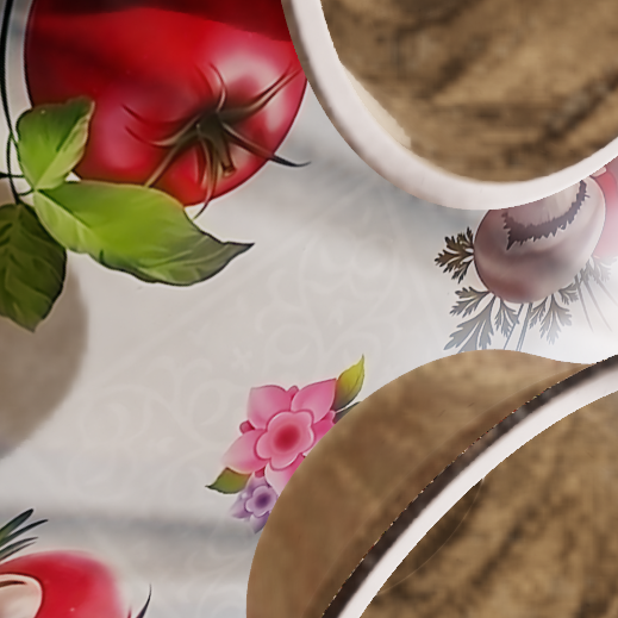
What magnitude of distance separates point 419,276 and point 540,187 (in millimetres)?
64

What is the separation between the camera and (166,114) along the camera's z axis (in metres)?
0.181

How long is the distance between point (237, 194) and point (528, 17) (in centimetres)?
9.4

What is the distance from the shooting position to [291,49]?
0.192 metres

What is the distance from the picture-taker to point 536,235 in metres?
0.266

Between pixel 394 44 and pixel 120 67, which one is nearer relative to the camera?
pixel 120 67

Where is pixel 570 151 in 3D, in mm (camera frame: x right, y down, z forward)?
(63, -38, 192)

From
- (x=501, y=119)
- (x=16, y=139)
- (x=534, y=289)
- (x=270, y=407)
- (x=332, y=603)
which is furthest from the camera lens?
(x=534, y=289)

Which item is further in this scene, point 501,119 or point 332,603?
point 501,119

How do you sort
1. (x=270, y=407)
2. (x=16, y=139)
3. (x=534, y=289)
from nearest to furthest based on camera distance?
(x=16, y=139) → (x=270, y=407) → (x=534, y=289)

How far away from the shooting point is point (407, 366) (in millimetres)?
257

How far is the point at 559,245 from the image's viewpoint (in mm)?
274

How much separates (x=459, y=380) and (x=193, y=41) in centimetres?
9.8

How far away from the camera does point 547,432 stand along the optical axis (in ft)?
0.687

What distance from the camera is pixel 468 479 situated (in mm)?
120

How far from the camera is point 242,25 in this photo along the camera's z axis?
0.183m

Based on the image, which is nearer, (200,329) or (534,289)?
(200,329)

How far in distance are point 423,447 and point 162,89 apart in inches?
4.00

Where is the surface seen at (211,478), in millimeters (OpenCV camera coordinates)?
(-29, 51, 231)

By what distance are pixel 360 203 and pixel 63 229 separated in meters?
0.085

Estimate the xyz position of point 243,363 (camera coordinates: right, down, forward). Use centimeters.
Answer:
(-1.9, 1.6, 22.1)

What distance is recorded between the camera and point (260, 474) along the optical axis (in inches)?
9.47
